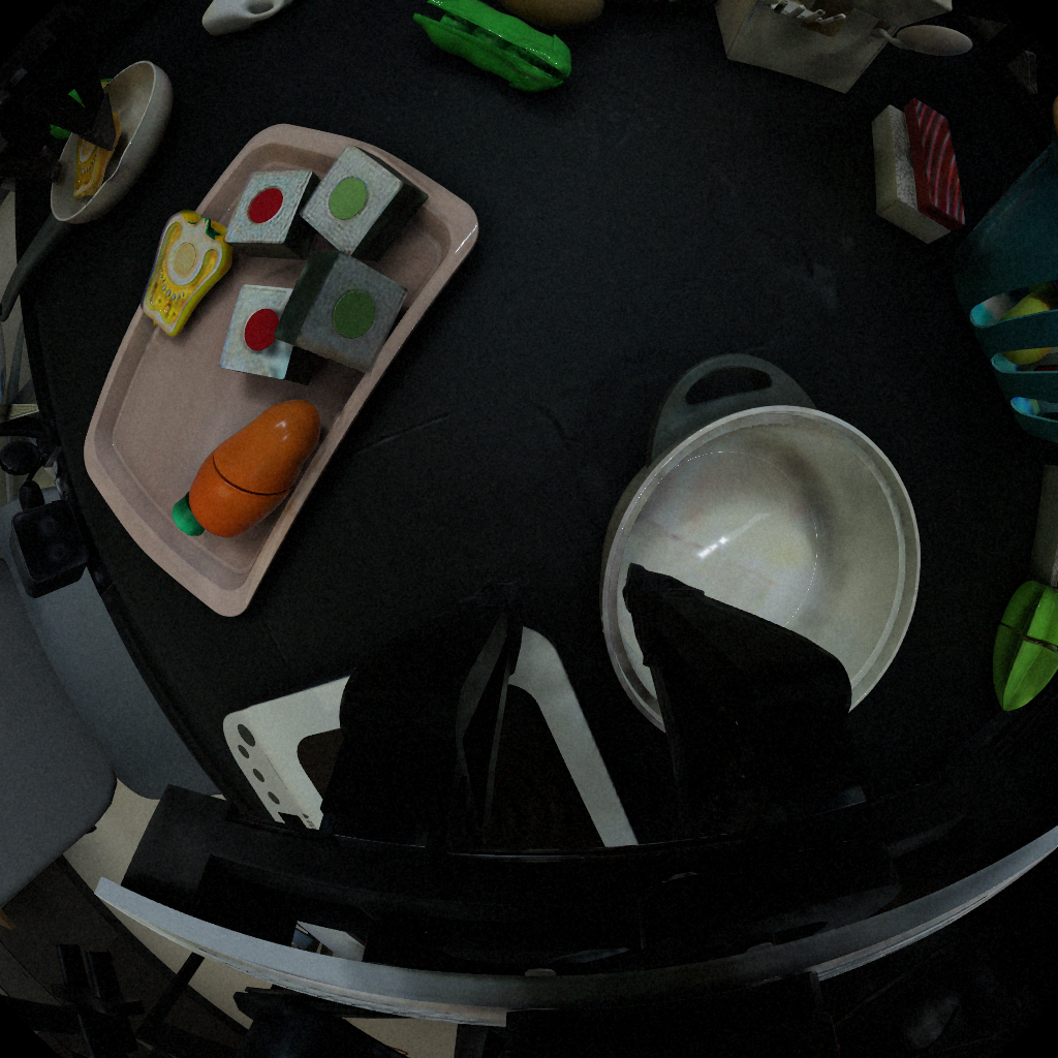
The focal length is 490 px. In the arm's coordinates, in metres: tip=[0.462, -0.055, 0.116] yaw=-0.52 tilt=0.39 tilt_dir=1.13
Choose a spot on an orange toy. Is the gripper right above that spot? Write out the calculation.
Orange toy: pixel (268, 440)
Where the gripper would land: (570, 544)
Offset right in the image ~ -0.112 m
Offset up in the image ~ 0.045 m
Image right, in the arm's axes = (cos(yaw), sin(yaw)) = (cos(-0.52), sin(-0.52)) = (0.868, -0.497)
Image up, in the arm's axes = (-sin(yaw), cos(yaw)) = (0.497, 0.868)
Move = offset right * image right + offset up * image up = -0.112 * (0.868, -0.497) + 0.045 * (0.497, 0.868) = (-0.075, 0.095) m
Target = tip + move = (0.462, -0.055) + (-0.075, 0.095) = (0.387, 0.040) m
Length of the move = sqrt((-0.075)**2 + 0.095**2) = 0.121 m
Lined up (within 0.02 m)? 0.121 >= 0.02, so no
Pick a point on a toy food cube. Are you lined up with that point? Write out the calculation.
Toy food cube: pixel (362, 185)
Where the gripper would land: (570, 544)
Offset right in the image ~ -0.078 m
Offset up in the image ~ 0.147 m
Image right, in the arm's axes = (cos(yaw), sin(yaw)) = (cos(-0.52), sin(-0.52)) = (0.868, -0.497)
Image up, in the arm's axes = (-sin(yaw), cos(yaw)) = (0.497, 0.868)
Move = offset right * image right + offset up * image up = -0.078 * (0.868, -0.497) + 0.147 * (0.497, 0.868) = (0.005, 0.166) m
Target = tip + move = (0.462, -0.055) + (0.005, 0.166) = (0.467, 0.111) m
Length of the move = sqrt(0.005**2 + 0.166**2) = 0.166 m
Lined up (within 0.02 m)? 0.166 >= 0.02, so no
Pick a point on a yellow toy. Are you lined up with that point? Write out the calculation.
Yellow toy: pixel (183, 274)
Where the gripper would land: (570, 544)
Offset right in the image ~ -0.179 m
Offset up in the image ~ 0.132 m
Image right, in the arm's axes = (cos(yaw), sin(yaw)) = (cos(-0.52), sin(-0.52)) = (0.868, -0.497)
Image up, in the arm's axes = (-sin(yaw), cos(yaw)) = (0.497, 0.868)
Move = offset right * image right + offset up * image up = -0.179 * (0.868, -0.497) + 0.132 * (0.497, 0.868) = (-0.090, 0.204) m
Target = tip + move = (0.462, -0.055) + (-0.090, 0.204) = (0.372, 0.149) m
Length of the move = sqrt((-0.090)**2 + 0.204**2) = 0.223 m
Lined up (within 0.02 m)? 0.223 >= 0.02, so no
